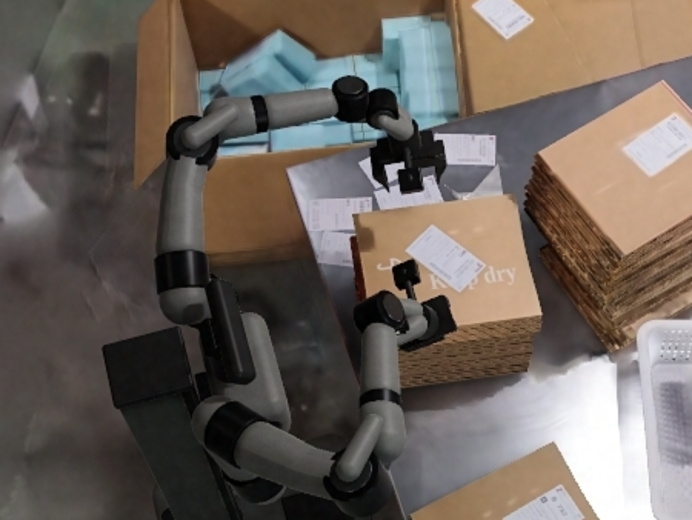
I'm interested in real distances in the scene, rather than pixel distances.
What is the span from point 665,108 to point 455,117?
39.27 inches

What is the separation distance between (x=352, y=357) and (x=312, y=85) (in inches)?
47.98

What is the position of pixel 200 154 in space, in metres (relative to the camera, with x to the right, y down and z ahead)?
(-0.239, -0.173, 2.216)

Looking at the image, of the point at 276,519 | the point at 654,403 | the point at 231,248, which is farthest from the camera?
the point at 231,248

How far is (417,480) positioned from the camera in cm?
249.2

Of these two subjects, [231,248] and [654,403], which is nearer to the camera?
[654,403]

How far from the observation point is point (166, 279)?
215.7 cm

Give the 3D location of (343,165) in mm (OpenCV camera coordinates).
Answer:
(-5, -200, 2842)

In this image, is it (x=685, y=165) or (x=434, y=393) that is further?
(x=434, y=393)

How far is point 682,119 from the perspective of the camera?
2.449m

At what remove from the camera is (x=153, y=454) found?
227.8 centimetres

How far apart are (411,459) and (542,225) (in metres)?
0.504

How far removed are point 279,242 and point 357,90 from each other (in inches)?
40.45

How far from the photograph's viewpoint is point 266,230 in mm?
3239

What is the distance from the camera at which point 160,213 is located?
2.204m

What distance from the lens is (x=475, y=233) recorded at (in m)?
2.471

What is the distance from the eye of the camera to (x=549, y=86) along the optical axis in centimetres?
312.8

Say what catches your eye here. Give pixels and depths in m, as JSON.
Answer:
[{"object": "white shipping label", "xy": [454, 266], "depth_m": 2.434}, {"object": "flat brown mailer box", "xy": [537, 511], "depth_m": 2.443}]
